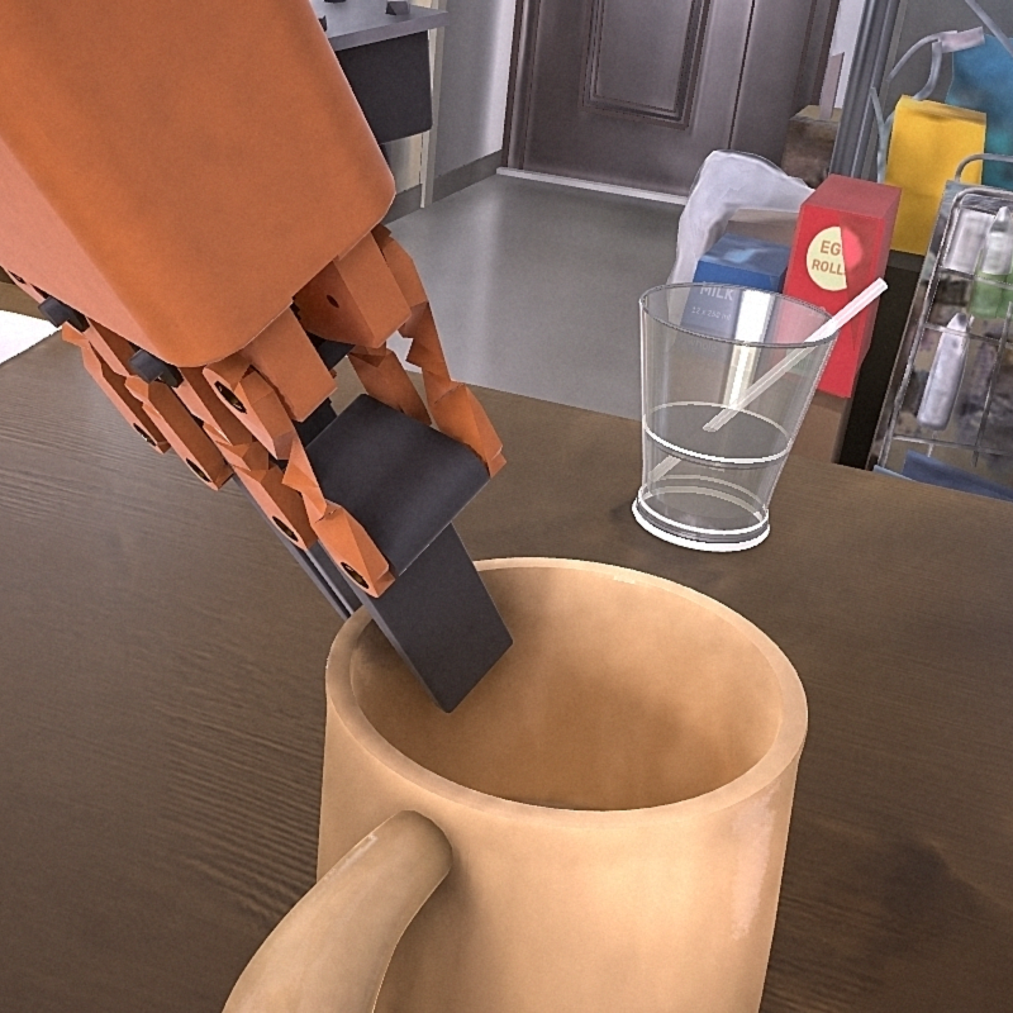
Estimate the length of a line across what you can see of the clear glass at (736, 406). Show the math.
Real span ≈ 12.2 cm
Endpoints: (731, 550), (741, 286)
Apparent span = √((741 - 731)² + (550 - 286)²) = 264 px
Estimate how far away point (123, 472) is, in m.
0.57
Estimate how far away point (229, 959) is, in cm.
31.9
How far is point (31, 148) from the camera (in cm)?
13.2
